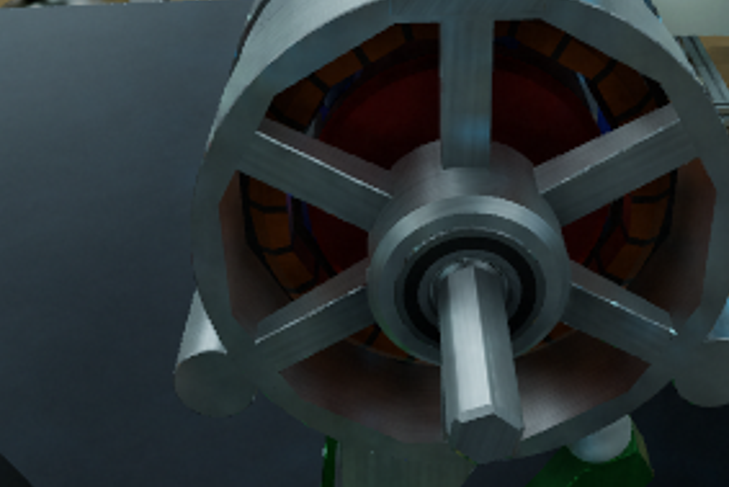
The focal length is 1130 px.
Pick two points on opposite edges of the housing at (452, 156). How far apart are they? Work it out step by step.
True size ≈ 9.0 cm
Endpoints: (195, 278), (682, 49)
Size in pixels = √((682 − 195)² + (278 − 49)²) = 538 px
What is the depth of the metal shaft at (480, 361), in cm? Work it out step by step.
True size ≈ 1.0 cm
Endpoints: (443, 366), (512, 357)
Size in pixels = √((512 − 443)² + (366 − 357)²) = 70 px
Depth = focal length × true size / size in pixels = 1130 × 1.0 / 70 = 16.1 cm
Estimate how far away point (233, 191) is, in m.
0.21
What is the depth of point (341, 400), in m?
0.22
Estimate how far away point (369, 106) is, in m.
0.20
